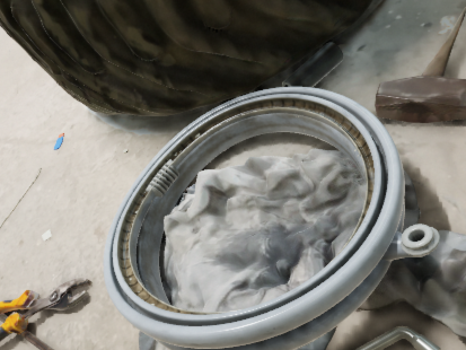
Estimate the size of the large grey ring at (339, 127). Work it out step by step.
Physical span ≈ 29.9 cm
Opposite edges: (134, 326), (385, 129)
Span in pixels = √((385 - 134)² + (326 - 129)²) = 319 px
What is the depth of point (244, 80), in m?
0.576
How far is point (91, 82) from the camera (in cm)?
59.4
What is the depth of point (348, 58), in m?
0.572
